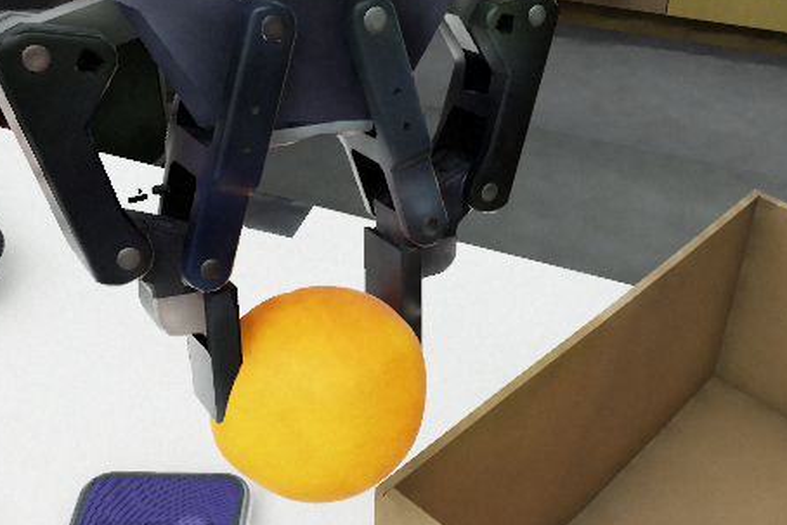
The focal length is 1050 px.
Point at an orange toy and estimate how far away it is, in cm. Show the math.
Pixel: (328, 421)
Edge pixels: (291, 500), (355, 289)
Span in pixels = √((355 − 291)² + (500 − 289)²) = 220 px
Actual span ≈ 5.5 cm
Depth = focal length × actual span ÷ span in pixels = 1050 × 5.5 ÷ 220 = 26.2 cm
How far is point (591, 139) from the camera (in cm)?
215.1
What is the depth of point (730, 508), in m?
0.463
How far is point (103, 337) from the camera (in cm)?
53.3
